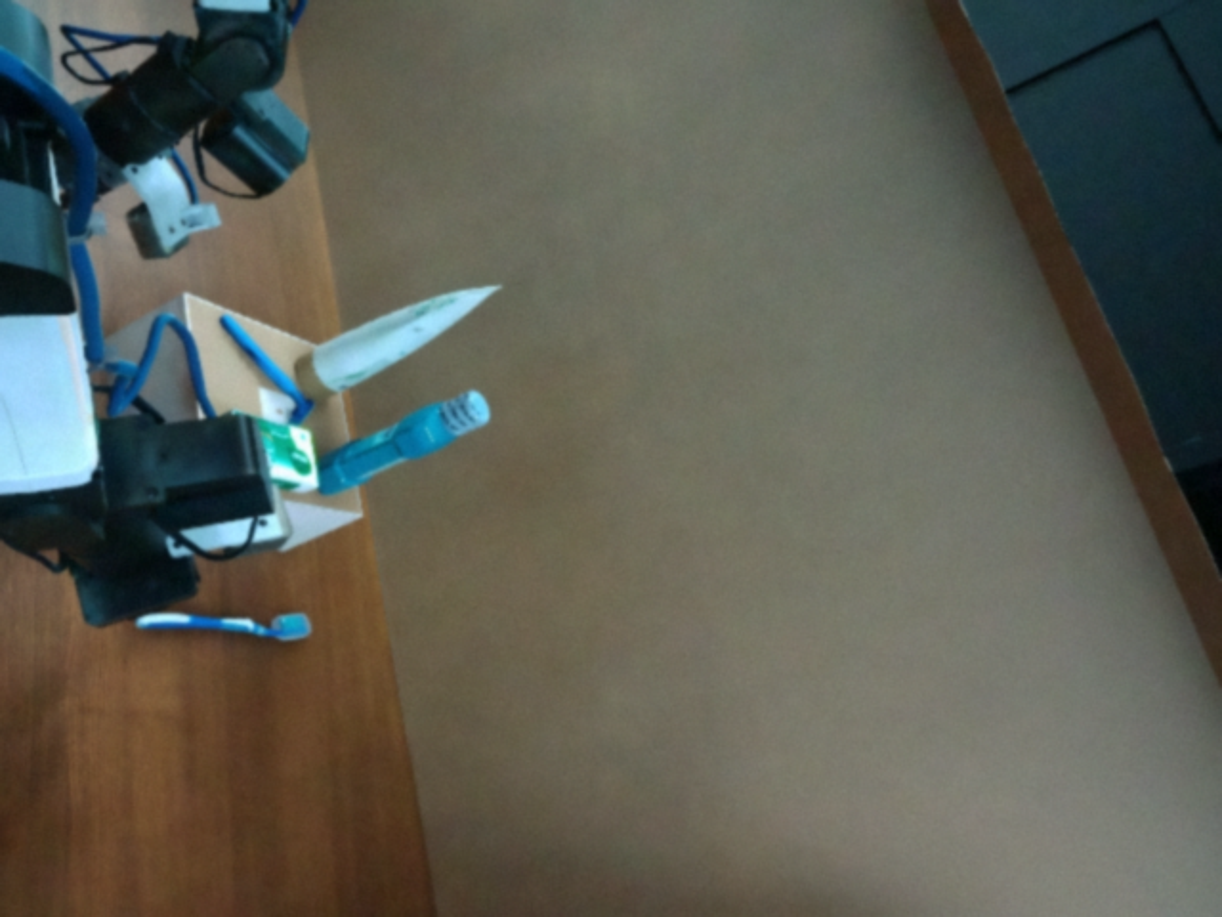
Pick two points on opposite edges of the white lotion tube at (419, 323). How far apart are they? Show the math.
Actual span ≈ 19.0 cm
Opposite edges: (317, 375), (494, 286)
Span in the image = √((494 − 317)² + (375 − 286)²) = 198 px
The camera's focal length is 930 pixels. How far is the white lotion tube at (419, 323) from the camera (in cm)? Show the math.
Depth = focal length × actual span / span in the image = 930 × 19.0 / 198 = 89.2 cm
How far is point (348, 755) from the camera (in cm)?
91.7
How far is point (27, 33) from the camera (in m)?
0.274
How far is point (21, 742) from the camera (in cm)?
64.5
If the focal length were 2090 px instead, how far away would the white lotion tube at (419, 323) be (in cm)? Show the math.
Depth = focal length × actual span / span in the image = 2090 × 19.0 / 198 = 200.6 cm
